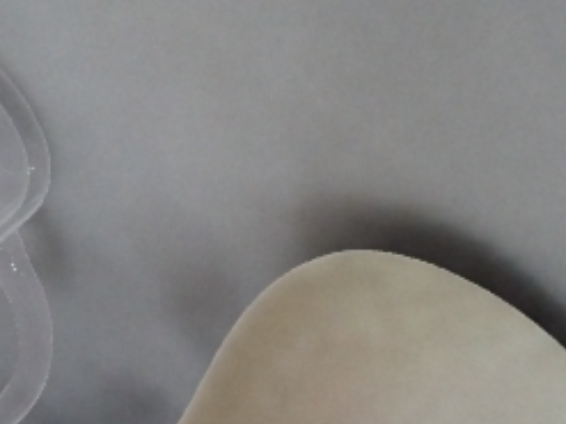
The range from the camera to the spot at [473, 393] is 319 mm.
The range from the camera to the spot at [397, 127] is 346 mm.
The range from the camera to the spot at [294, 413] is 322 mm.
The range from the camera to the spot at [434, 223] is 357 mm.
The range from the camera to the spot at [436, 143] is 341 mm.
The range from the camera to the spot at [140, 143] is 415 mm.
